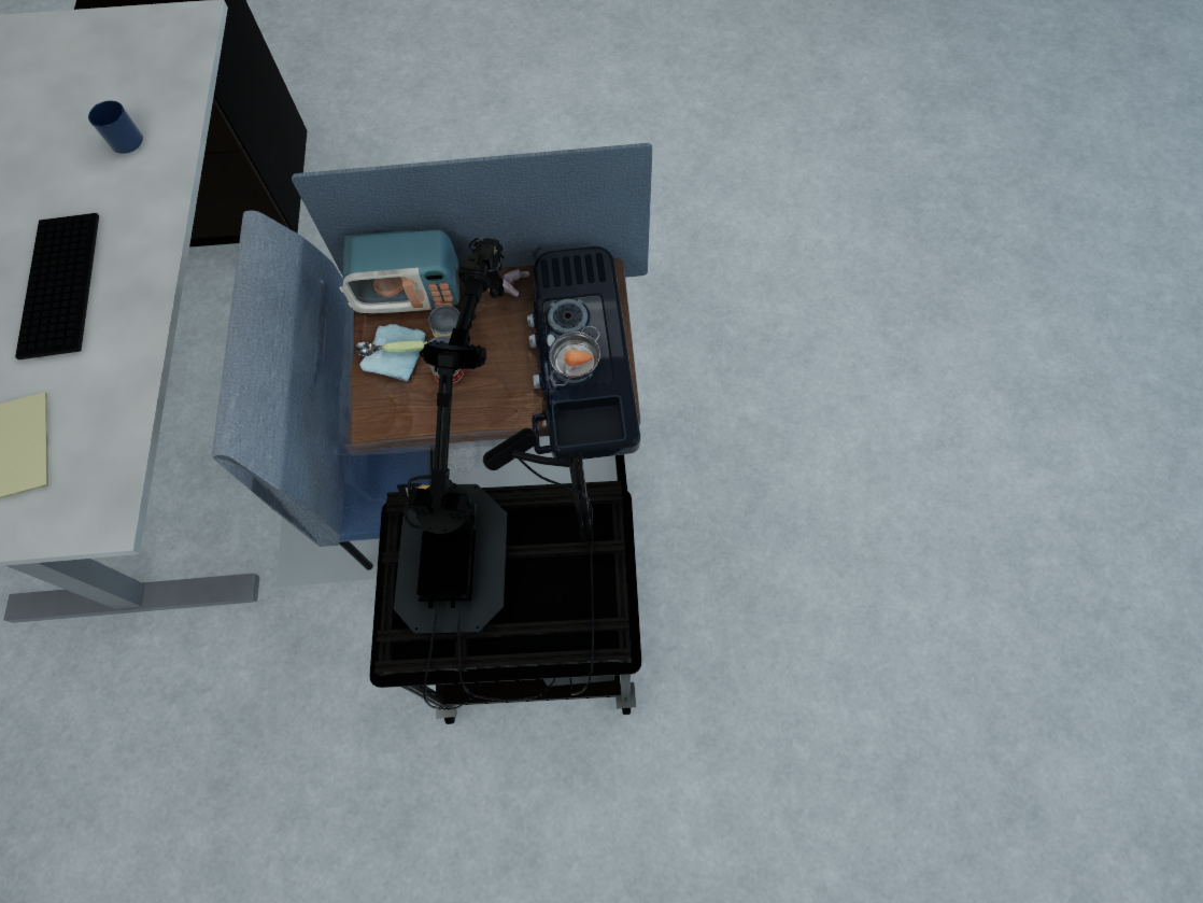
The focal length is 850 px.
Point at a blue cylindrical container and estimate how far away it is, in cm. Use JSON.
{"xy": [102, 118], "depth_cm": 200.5}
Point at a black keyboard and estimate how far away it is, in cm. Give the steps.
Pixel: (66, 272)
Edges: (28, 282), (89, 290)
Size in the image = sqrt((89 - 28)**2 + (290 - 282)**2) = 62 px
Real size ~ 13.5 cm
Depth = focal length * real size / size in the image = 850 * 13.5 / 62 = 185.1 cm
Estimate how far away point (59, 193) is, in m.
1.99
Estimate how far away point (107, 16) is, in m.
2.24
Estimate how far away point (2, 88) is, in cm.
213.3
